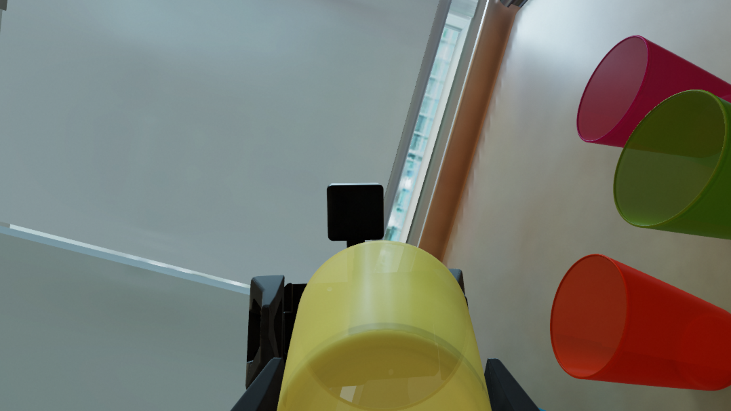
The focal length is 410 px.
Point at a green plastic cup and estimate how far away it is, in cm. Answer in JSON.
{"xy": [698, 136], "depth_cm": 24.5}
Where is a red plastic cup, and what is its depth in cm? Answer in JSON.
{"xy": [668, 338], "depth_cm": 22.0}
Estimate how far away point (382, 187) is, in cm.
30.0
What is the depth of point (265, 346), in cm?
18.7
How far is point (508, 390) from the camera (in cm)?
10.4
